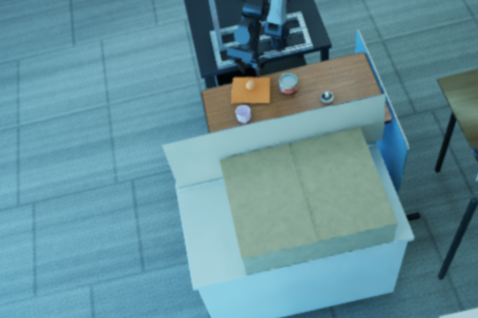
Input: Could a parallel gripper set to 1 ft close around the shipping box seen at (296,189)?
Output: no
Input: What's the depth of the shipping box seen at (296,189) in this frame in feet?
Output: roughly 7 ft
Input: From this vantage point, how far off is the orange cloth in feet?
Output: roughly 8 ft
